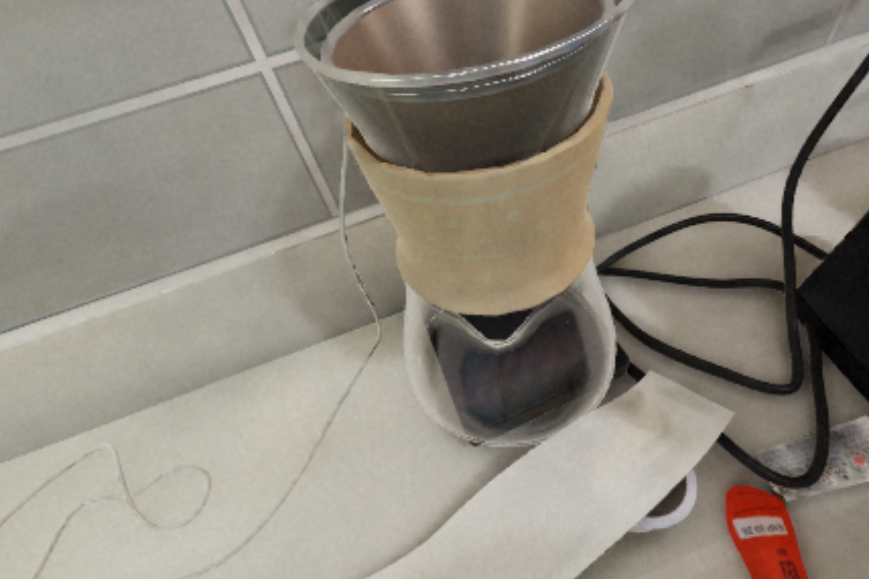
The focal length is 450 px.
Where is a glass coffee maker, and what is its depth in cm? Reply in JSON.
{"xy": [504, 391], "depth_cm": 23.2}
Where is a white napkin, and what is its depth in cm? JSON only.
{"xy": [508, 537], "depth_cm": 24.7}
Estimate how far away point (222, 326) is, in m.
0.33
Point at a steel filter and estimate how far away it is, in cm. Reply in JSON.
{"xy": [465, 80], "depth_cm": 11.2}
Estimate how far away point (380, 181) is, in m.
0.16
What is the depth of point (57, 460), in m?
0.35
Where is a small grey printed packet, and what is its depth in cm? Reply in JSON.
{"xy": [859, 445], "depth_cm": 26.8}
